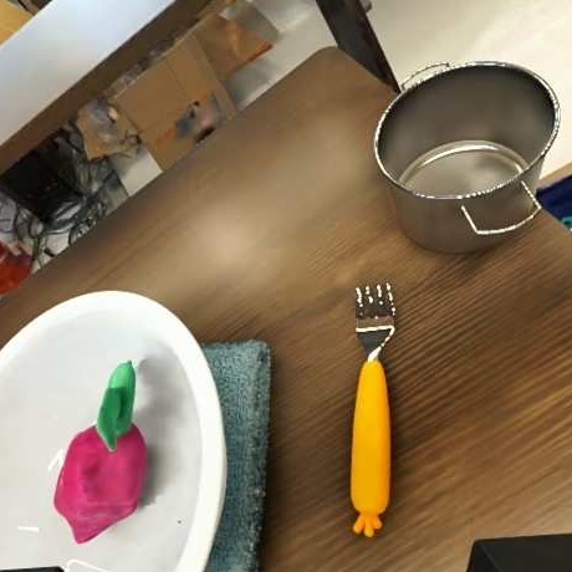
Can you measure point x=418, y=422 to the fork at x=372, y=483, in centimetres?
4.8
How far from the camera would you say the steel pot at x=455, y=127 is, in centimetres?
30.9
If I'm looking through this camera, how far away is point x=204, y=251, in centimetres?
36.9
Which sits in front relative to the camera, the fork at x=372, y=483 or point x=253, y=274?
fork at x=372, y=483
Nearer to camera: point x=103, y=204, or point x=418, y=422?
point x=418, y=422
